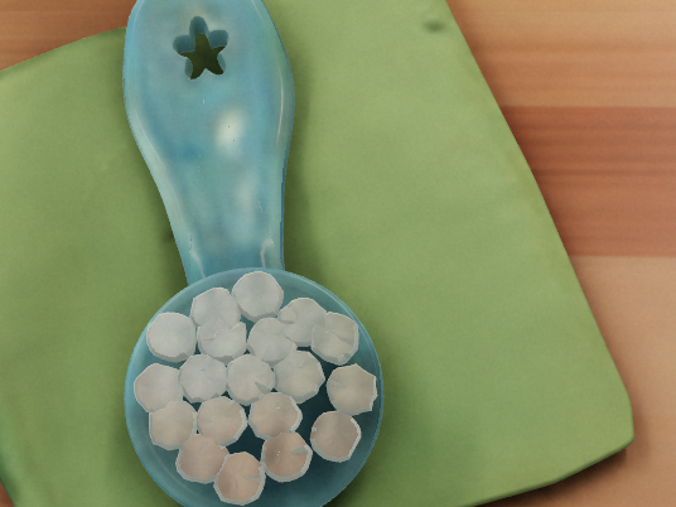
Prompt: In this image, which is closer: the point at (411, 64) or the point at (257, 308)?
Response: The point at (257, 308)

Prompt: which one closer to camera, the point at (415, 141) or the light blue brush @ (259, 367)?
Response: The light blue brush @ (259, 367)

Prompt: Work out how far the light blue brush @ (259, 367) is from the point at (411, 64). No need to be exact.
Response: 8 centimeters

Prompt: dist the point at (390, 467) to the point at (47, 418)? No need to be exact.
Response: 6 centimeters

Prompt: Find the depth of the point at (109, 365). No need to be exact.
Response: 23 centimeters

Prompt: Looking at this photo, what's the depth of the point at (265, 215)? No need to be exact.
Response: 23 centimeters

Prompt: Guess how far the point at (390, 467) is from the lens. No need to be exact.
Response: 22 centimeters

